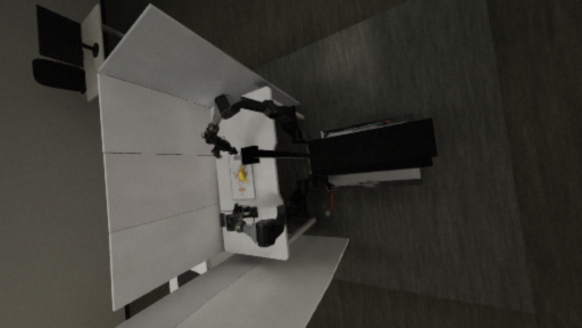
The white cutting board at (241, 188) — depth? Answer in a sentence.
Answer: The distance between the lens and the white cutting board at (241, 188) is 1.38 meters.
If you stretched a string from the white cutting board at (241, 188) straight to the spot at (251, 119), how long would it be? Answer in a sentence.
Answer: The 3D distance between the white cutting board at (241, 188) and the spot at (251, 119) comes to 0.52 meters.
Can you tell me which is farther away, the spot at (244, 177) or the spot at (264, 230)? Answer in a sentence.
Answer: In this photo, of the spot at (244, 177) and the spot at (264, 230), the more distant one is the spot at (244, 177).
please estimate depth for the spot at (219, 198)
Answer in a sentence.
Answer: The range from the camera to the spot at (219, 198) is 1.50 meters.
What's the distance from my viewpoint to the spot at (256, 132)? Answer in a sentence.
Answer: From where the picture was taken, the spot at (256, 132) is about 1.31 meters away.
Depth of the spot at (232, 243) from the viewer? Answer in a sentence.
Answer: The camera sees the spot at (232, 243) at a depth of 1.44 meters.
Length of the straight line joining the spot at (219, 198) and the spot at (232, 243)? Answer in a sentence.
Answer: The real-world distance between the spot at (219, 198) and the spot at (232, 243) is approximately 0.36 meters.
